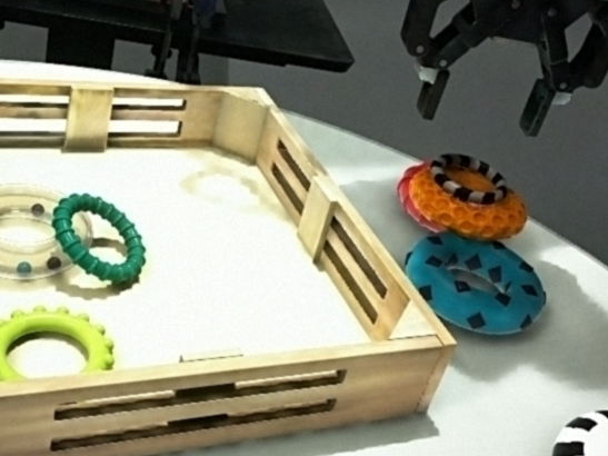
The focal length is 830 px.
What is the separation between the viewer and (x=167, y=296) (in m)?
0.497

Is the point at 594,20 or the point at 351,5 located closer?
the point at 594,20

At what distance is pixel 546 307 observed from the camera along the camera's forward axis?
0.596 metres

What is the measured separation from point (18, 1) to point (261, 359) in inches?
22.68

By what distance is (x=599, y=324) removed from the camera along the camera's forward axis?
0.595 meters

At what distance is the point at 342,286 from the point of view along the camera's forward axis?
53.8cm

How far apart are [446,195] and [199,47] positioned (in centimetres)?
39.3

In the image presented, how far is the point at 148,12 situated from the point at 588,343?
22.37 inches

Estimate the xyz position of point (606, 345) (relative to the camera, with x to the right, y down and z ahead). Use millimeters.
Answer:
(207, 80, 575)

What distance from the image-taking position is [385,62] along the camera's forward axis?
197.4cm

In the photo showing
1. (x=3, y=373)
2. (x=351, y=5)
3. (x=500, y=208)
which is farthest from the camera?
(x=351, y=5)

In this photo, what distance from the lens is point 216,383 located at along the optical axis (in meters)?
0.388

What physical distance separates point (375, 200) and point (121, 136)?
0.205 metres

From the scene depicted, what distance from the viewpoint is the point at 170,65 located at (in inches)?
94.54

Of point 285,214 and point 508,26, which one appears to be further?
point 285,214

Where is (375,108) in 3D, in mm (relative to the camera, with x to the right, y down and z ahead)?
(174, -294, 2030)

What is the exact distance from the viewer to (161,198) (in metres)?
0.583
